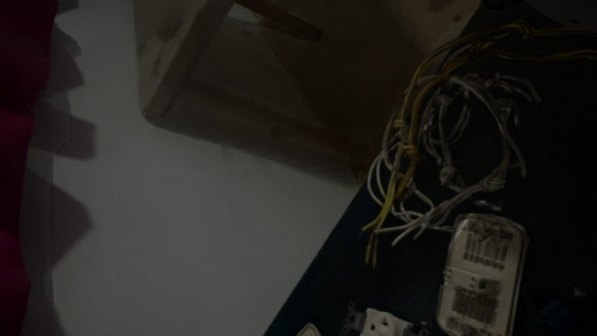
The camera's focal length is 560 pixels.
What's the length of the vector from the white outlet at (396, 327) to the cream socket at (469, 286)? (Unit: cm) 9.4 centimeters
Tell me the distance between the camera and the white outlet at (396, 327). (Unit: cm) 51.7 centimeters
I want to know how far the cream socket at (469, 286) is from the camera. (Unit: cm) 45.5 centimeters
